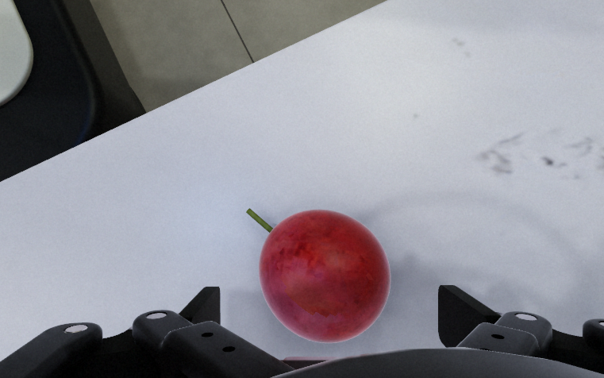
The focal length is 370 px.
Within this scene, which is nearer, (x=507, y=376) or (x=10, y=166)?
(x=507, y=376)

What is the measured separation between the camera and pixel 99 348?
0.310ft

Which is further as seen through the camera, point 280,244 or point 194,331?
point 280,244

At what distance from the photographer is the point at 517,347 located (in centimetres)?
7.2

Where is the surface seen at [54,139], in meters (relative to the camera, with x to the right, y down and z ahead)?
(-0.356, -0.071, 0.529)

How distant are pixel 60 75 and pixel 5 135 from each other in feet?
0.38

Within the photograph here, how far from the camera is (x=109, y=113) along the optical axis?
0.57 m

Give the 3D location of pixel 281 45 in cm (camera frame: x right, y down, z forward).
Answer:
(-4.5, -31.4, 80.7)

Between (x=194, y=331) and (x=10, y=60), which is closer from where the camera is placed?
(x=194, y=331)

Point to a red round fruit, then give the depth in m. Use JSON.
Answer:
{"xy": [328, 271], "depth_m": 0.151}

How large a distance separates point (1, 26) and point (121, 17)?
0.31 m

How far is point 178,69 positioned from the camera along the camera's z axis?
798 millimetres

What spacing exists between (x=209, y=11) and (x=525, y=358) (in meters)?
0.92

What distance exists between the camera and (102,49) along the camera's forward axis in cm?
65.9

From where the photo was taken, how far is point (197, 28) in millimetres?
810

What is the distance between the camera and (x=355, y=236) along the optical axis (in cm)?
16.2

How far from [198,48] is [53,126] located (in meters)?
0.37

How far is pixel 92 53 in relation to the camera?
588 mm
